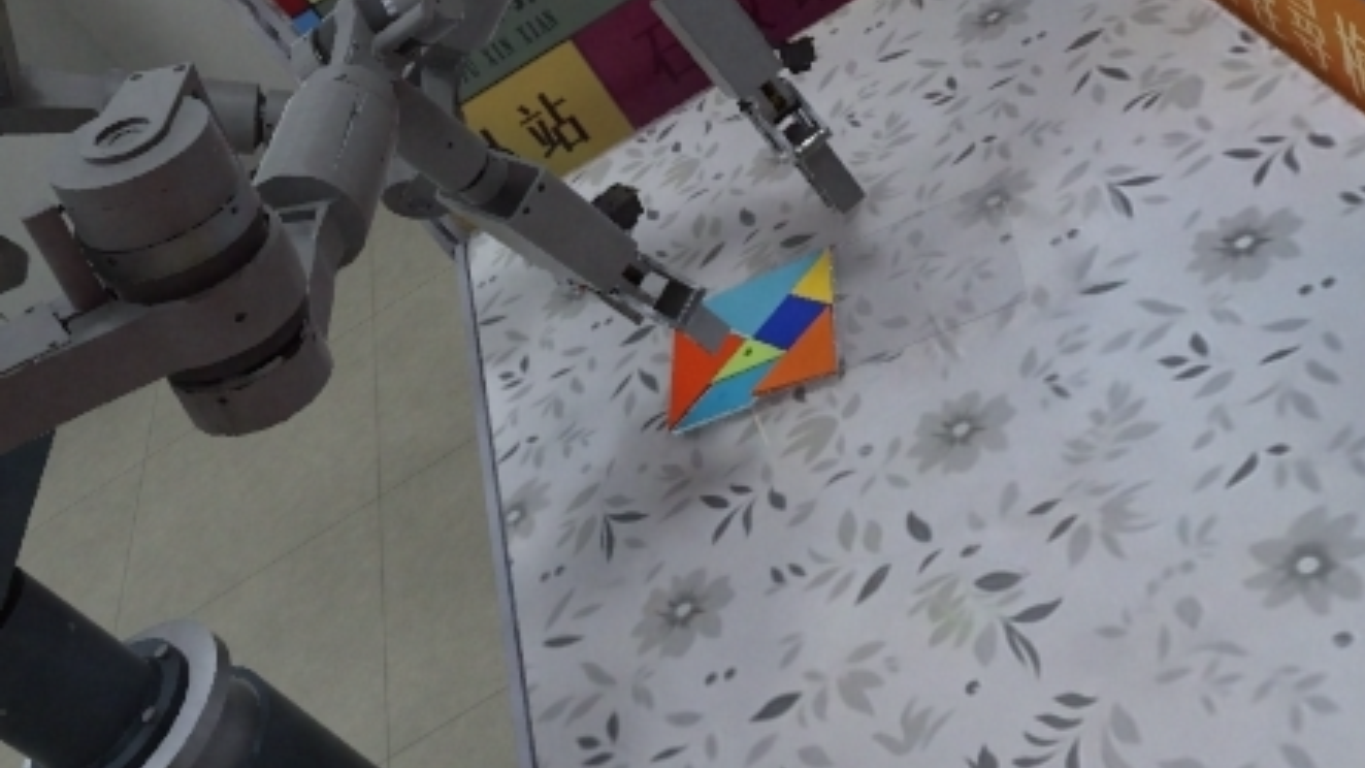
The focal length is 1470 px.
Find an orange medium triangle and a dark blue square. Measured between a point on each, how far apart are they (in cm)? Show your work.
Orange medium triangle: pixel (806, 366), depth ≈ 108.8 cm
Dark blue square: pixel (790, 326), depth ≈ 113.4 cm
Gap across the image ≈ 3.1 cm
Depth gap = 113.4 - 108.8 = 4.6 cm
Straight-line distance = √(gap across the image² + depth gap²) = √(3.1² + 4.6²) = 5.5 cm
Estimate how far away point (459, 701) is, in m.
2.157
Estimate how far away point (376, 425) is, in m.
2.803
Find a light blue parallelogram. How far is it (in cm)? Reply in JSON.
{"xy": [716, 397], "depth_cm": 111.7}
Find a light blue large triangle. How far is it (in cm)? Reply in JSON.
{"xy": [747, 317], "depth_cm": 116.9}
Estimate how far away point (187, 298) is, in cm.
54.3
